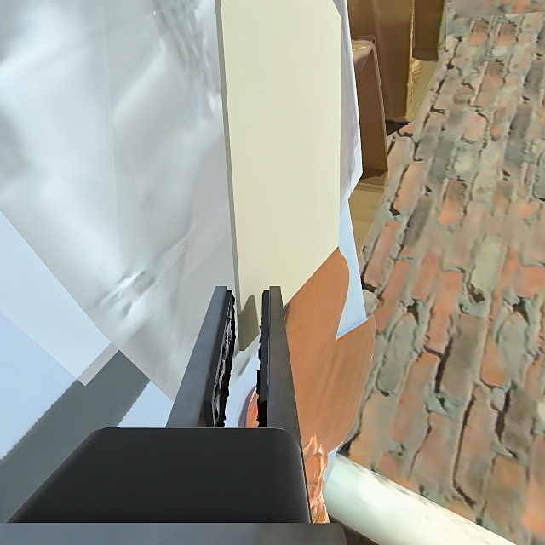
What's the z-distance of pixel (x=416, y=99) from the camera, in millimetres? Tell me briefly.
The camera sees pixel (x=416, y=99) at a depth of 1231 mm.
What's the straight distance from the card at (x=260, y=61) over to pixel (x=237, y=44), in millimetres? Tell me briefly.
The actual distance between the card at (x=260, y=61) and pixel (x=237, y=44) is close to 19 mm.
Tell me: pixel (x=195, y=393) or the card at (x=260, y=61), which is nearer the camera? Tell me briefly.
From the camera's viewpoint, the closer of pixel (x=195, y=393) and the card at (x=260, y=61) is pixel (x=195, y=393).
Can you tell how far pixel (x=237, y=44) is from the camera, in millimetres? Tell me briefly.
Pixel (x=237, y=44) has a depth from the camera of 116 mm.
